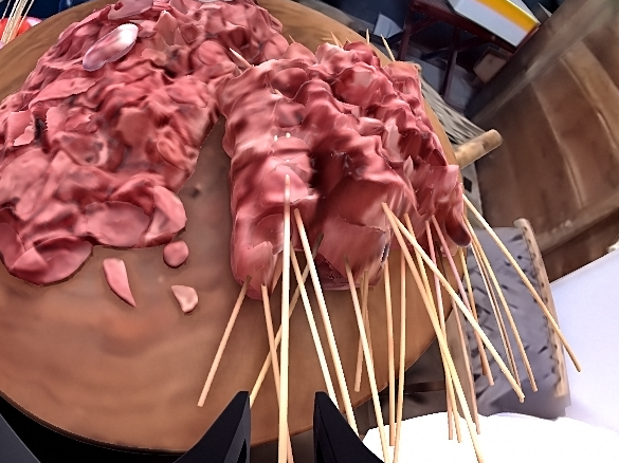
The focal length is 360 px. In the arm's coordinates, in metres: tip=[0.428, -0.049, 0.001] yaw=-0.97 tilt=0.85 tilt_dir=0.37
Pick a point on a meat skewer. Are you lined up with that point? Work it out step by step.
Meat skewer: pixel (287, 190)
Where the gripper would land if lowered straight down: (249, 406)
Error right in the image ≈ 0.009 m
Error up in the image ≈ 0.100 m
Image right, in the arm's axes = (cos(yaw), sin(yaw)) = (cos(-0.97), sin(-0.97)) = (0.565, -0.825)
Image up, in the arm's axes = (-sin(yaw), cos(yaw)) = (0.825, 0.565)
Move = error right × image right + error up × image up = 0.009 × (0.565, -0.825) + 0.100 × (0.825, 0.565) = (0.088, 0.049) m
Target = tip + move = (0.428, -0.049) + (0.088, 0.049) = (0.516, 0.000) m
Length of the move = √(0.088² + 0.049²) = 0.101 m
Lined up (within 0.02 m)? 0.101 ≥ 0.02, so no
